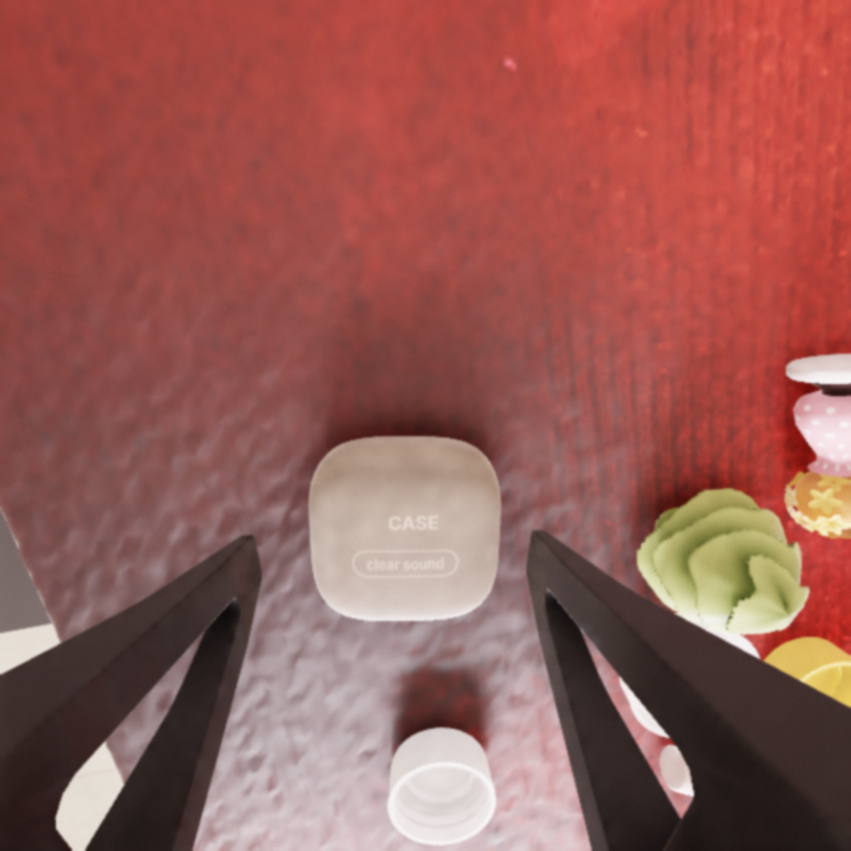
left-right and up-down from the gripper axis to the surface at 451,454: 0.014 m to the right, then 0.024 m up
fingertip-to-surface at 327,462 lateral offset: 0.016 m to the left
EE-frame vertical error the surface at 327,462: 0.022 m up
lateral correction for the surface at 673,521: right
